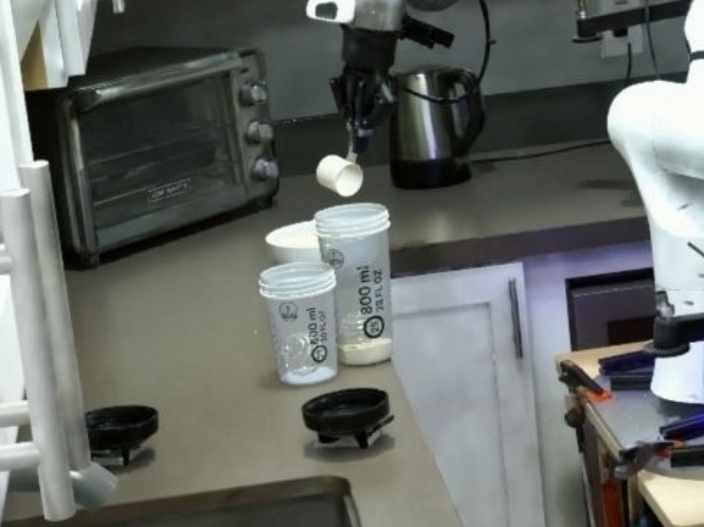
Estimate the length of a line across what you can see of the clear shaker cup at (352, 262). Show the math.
Real size ≈ 20.0 cm
Edges: (351, 204), (355, 364)
Size in the image = sqrt((355 - 351)^2 + (364 - 204)^2) = 160 px
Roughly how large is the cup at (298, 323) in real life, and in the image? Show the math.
Real size ≈ 15.4 cm
Edges: (296, 262), (300, 384)
Size in the image = sqrt((300 - 296)^2 + (384 - 262)^2) = 122 px
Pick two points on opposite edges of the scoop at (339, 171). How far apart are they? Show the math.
Real size ≈ 6.0 cm
Edges: (331, 155), (351, 194)
Size in the image = sqrt((351 - 331)^2 + (194 - 155)^2) = 44 px
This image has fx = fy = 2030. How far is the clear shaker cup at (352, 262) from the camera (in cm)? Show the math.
Depth = focal length * real size / size in the image = 2030 * 20.0 / 160 = 253.8 cm
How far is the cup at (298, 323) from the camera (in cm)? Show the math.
Depth = focal length * real size / size in the image = 2030 * 15.4 / 122 = 256.2 cm
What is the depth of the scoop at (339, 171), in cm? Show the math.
Depth = focal length * real size / size in the image = 2030 * 6.0 / 44 = 276.8 cm
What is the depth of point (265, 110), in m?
3.40
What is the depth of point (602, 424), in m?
2.62
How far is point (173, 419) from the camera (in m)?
2.37
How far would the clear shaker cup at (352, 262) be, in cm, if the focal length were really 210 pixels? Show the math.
Depth = focal length * real size / size in the image = 210 * 20.0 / 160 = 26.2 cm
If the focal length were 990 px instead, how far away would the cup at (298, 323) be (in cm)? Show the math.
Depth = focal length * real size / size in the image = 990 * 15.4 / 122 = 125.0 cm
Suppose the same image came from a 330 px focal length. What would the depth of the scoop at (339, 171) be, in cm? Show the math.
Depth = focal length * real size / size in the image = 330 * 6.0 / 44 = 45.0 cm
